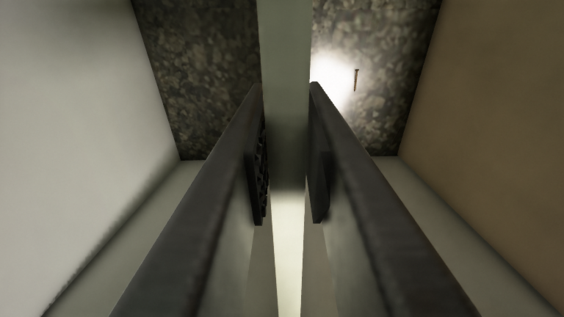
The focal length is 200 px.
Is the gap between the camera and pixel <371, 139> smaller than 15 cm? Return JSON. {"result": false}
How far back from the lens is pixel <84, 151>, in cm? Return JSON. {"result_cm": 18.5}
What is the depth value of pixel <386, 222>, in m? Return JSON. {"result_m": 0.026}
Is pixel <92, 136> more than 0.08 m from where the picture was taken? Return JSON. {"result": true}
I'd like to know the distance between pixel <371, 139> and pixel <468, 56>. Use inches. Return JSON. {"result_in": 5.9}
